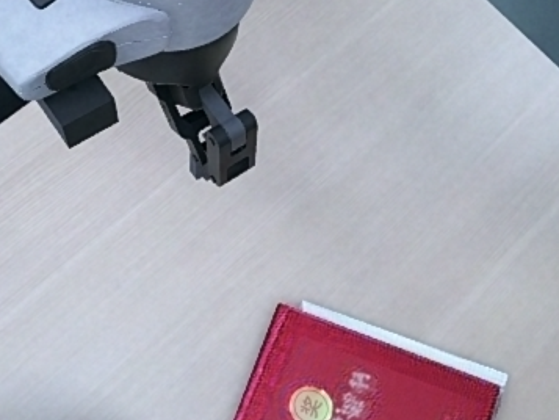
- pixel (171, 132) z-depth: 836 mm
- viewer distance to the red certificate booklet at (315, 391): 759 mm
- estimated depth of pixel (212, 359): 773 mm
- closer one (pixel (207, 264), pixel (158, 91)): Pixel (158, 91)
- estimated depth of pixel (445, 253): 823 mm
- pixel (302, 257) range from camera: 809 mm
